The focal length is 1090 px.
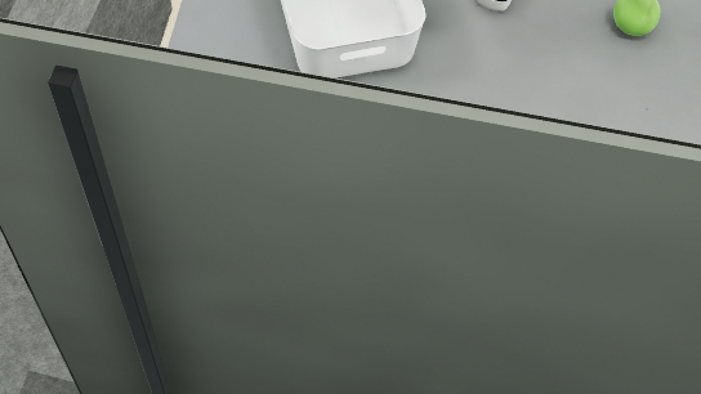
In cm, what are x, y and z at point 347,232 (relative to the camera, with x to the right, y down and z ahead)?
(-0.4, 4.1, 127.5)

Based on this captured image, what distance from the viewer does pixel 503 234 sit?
3.962ft

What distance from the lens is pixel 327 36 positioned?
5.634ft

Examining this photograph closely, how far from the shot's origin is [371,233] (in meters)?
1.27

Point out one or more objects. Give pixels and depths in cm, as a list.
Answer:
- green pear [634, 10]: 169.2 cm

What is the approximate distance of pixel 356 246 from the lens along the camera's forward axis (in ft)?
4.26

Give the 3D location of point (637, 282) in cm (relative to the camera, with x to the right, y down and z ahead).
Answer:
(32.0, 9.6, 123.5)

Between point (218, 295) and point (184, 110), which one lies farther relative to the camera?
point (218, 295)

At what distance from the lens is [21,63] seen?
111.7cm

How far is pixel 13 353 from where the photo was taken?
7.424ft

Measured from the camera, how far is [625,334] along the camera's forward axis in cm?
134.5

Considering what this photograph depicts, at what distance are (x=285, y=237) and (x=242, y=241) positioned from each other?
0.06m

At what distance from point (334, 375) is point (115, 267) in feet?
1.32

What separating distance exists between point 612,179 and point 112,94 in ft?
1.69

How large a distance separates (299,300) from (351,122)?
17.09 inches

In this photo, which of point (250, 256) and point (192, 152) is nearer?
point (192, 152)

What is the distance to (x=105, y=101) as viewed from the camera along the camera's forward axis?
3.753ft

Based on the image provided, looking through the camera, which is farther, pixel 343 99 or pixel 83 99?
pixel 83 99
